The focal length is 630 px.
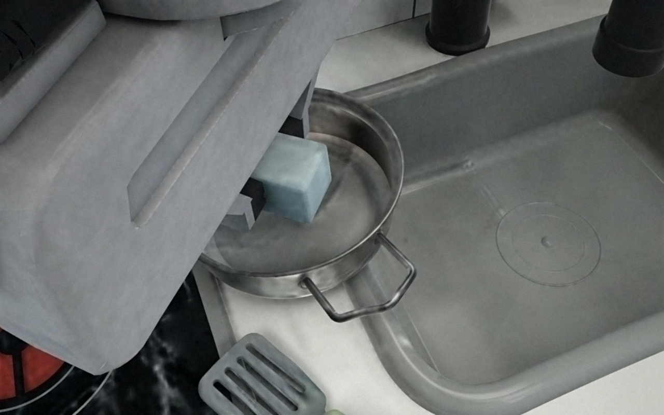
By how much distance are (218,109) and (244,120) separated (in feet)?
0.046

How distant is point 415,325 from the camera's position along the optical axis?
1.055 feet

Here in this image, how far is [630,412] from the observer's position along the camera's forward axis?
0.226 meters

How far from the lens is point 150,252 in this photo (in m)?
0.152

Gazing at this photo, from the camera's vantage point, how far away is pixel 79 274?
12.7 centimetres

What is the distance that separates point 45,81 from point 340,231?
0.168 m

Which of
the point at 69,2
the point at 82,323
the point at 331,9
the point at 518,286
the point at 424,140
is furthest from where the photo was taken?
the point at 424,140

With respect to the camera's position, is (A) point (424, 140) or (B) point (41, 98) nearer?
(B) point (41, 98)

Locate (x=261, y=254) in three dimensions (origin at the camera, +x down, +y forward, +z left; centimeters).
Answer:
(2.0, 27.0, 3.0)

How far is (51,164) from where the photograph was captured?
0.367 feet

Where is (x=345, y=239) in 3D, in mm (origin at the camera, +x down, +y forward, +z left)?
(14, 270, -6)

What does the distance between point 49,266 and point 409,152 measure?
0.876 ft

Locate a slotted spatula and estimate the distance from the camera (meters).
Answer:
(309, 405), 0.230 meters

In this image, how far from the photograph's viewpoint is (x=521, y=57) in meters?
0.346

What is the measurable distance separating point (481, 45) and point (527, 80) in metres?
0.035

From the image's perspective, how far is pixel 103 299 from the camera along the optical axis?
13.9 centimetres

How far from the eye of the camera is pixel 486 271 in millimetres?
339

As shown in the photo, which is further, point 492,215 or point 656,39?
point 492,215
